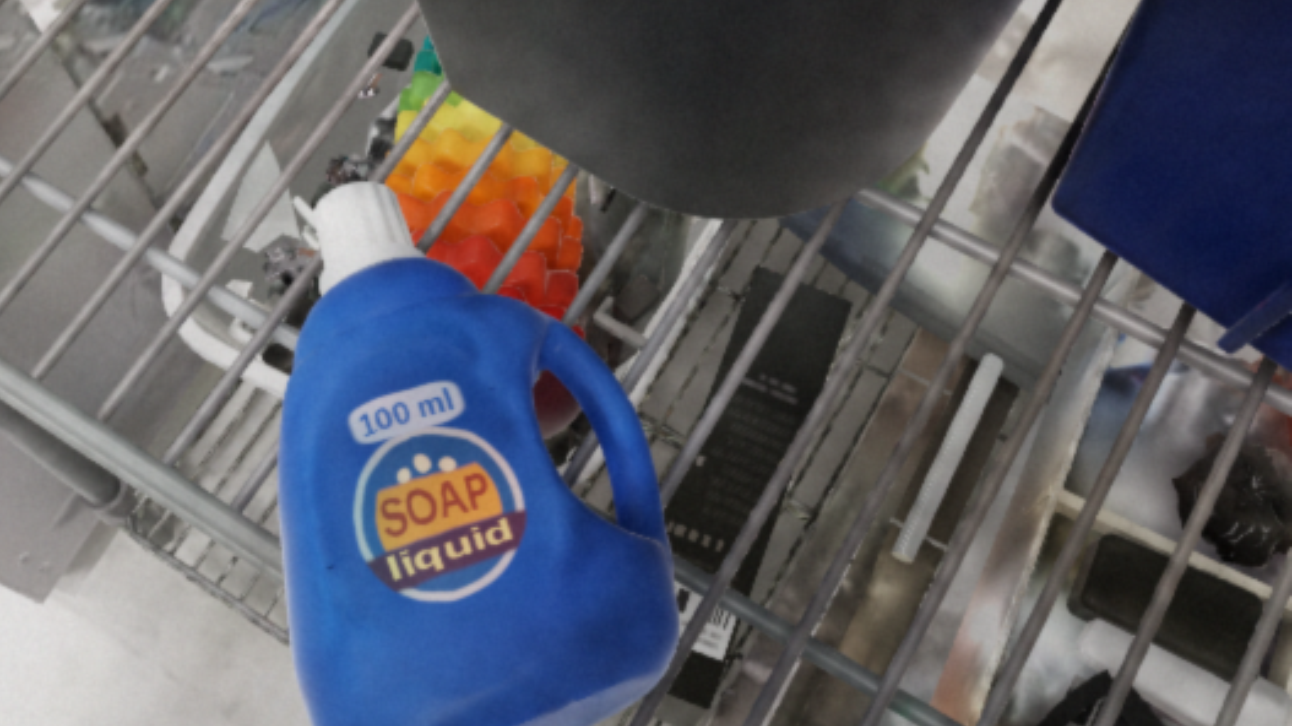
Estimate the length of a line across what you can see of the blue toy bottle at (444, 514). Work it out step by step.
Physical size: about 7.5 cm
Opposite edges: (282, 546), (656, 474)
Size in the image = sqrt((656 - 282)^2 + (546 - 474)^2) = 381 px
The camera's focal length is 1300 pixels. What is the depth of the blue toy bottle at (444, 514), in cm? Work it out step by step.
Depth = focal length * physical size / size in the image = 1300 * 7.5 / 381 = 25.6 cm
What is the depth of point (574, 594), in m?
0.229
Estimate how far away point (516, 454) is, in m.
0.244
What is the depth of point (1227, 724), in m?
0.261
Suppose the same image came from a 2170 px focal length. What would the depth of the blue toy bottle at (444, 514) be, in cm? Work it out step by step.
Depth = focal length * physical size / size in the image = 2170 * 7.5 / 381 = 42.7 cm
